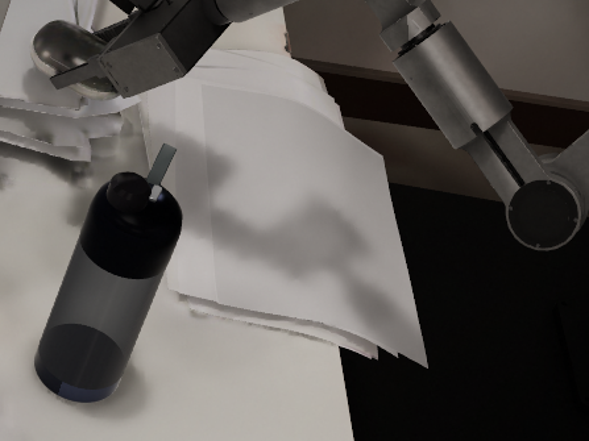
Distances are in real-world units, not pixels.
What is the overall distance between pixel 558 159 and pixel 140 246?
0.376 meters

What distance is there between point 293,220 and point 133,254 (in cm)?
38.1

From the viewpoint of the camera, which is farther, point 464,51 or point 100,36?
point 100,36

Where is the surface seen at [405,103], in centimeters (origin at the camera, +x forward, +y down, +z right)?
(392.7, -16.2, 15.3)

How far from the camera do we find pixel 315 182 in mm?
2676

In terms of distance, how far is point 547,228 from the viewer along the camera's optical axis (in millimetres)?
2355

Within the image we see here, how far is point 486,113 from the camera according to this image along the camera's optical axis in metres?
2.329

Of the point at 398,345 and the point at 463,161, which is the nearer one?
the point at 398,345

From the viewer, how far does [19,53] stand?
8.503 ft

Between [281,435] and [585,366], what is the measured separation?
803mm

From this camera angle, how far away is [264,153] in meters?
2.680

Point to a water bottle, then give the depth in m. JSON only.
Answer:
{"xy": [74, 357], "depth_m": 2.345}

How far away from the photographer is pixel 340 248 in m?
2.623

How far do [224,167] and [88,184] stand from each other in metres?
0.139

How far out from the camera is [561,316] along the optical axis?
3.211 meters

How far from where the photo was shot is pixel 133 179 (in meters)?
2.264

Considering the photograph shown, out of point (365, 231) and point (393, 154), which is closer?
point (365, 231)

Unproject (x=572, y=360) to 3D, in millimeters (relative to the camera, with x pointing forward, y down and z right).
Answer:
(3162, 155, 309)
